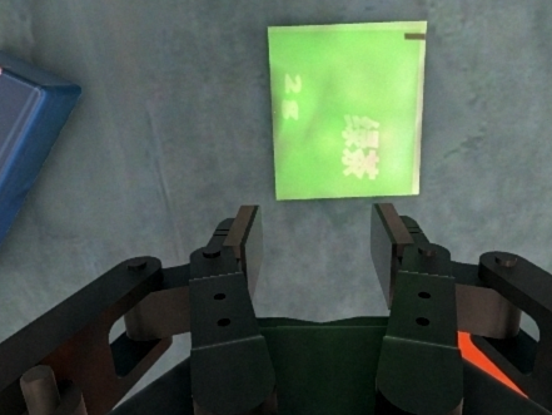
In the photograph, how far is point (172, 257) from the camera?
0.281 meters

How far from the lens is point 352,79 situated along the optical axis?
23.4cm

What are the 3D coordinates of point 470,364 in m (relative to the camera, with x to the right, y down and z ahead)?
(0.035, 0.028, 0.075)

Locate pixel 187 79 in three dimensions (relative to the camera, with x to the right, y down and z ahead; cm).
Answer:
(-5.0, -7.3, 24.6)

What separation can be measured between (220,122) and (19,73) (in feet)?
0.335

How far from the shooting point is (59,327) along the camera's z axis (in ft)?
0.297

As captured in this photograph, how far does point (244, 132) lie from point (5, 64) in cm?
12.5

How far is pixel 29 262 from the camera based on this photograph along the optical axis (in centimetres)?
28.8

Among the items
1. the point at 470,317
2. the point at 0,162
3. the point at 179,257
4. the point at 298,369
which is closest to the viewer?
the point at 298,369

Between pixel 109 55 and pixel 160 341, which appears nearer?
pixel 160 341

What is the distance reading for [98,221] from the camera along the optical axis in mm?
276

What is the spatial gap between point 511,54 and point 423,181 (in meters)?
0.085

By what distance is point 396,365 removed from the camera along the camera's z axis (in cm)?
6.4

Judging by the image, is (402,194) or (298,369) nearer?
(298,369)

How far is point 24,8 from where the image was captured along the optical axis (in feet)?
0.788

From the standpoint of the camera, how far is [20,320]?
0.302m

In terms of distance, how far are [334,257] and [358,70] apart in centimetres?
11.5

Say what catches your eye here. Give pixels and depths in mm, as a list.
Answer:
- dark blue box (24, 184): 260 mm
- green packet (336, 134): 243 mm
